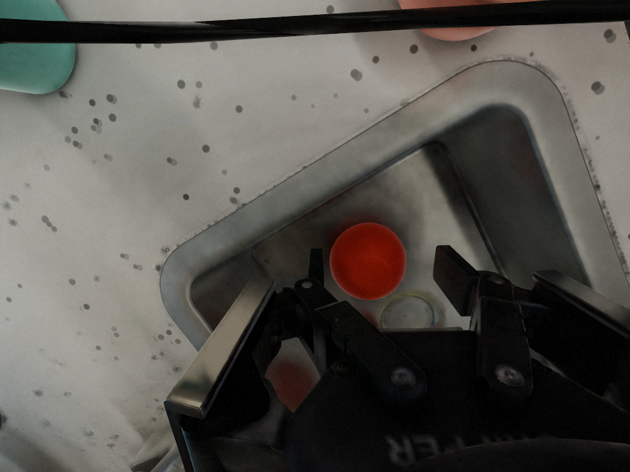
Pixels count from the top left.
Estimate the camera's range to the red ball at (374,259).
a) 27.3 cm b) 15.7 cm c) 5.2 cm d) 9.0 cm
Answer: b)
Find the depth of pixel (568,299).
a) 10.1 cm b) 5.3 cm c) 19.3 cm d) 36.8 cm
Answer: a)
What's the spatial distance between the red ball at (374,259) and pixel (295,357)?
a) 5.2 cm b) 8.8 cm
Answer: b)
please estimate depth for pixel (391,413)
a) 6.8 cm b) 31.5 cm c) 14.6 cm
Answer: a)
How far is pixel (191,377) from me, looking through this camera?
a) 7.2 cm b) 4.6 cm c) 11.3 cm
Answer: a)
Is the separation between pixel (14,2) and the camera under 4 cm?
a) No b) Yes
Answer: a)
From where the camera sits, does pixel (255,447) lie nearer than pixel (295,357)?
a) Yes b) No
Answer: a)
